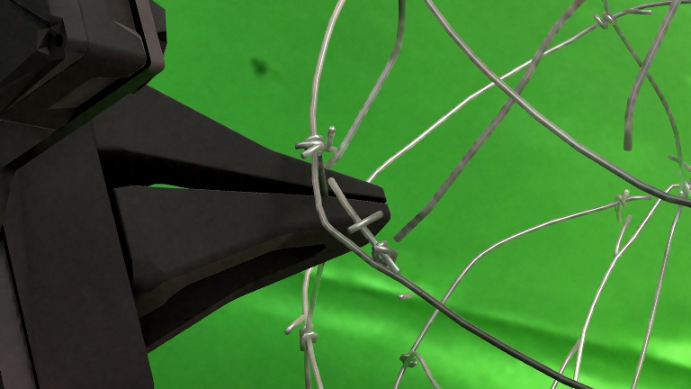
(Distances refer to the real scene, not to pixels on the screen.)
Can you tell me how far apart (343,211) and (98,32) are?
12.2 centimetres

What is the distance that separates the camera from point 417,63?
784 millimetres

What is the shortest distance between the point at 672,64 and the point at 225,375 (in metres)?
0.22

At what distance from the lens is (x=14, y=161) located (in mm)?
366

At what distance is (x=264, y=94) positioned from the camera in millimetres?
770

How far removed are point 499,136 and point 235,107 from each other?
0.308 feet

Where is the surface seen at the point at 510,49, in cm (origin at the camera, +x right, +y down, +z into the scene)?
(6.0, -5.3, 79.0)

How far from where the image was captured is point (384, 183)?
0.74 m

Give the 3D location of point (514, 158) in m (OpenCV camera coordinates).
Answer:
(0.058, -0.013, 0.746)

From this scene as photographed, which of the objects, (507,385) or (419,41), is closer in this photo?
(507,385)

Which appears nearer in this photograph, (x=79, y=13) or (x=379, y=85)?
(x=79, y=13)

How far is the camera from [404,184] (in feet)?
2.41

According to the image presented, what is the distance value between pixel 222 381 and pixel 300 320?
15.9 cm

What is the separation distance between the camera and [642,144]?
0.75m

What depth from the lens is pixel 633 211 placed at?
2.384ft

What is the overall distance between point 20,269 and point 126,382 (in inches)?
1.12

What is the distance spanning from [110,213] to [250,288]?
0.07 metres

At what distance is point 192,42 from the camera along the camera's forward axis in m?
0.79

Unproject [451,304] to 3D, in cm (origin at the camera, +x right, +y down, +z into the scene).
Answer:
(3.4, 3.5, 69.3)

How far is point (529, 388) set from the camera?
66.7 cm

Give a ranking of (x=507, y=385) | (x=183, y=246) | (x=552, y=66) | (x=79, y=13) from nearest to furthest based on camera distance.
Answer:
(x=79, y=13) < (x=183, y=246) < (x=507, y=385) < (x=552, y=66)

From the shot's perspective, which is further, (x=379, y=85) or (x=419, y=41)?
(x=419, y=41)

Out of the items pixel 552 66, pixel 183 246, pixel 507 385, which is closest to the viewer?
pixel 183 246
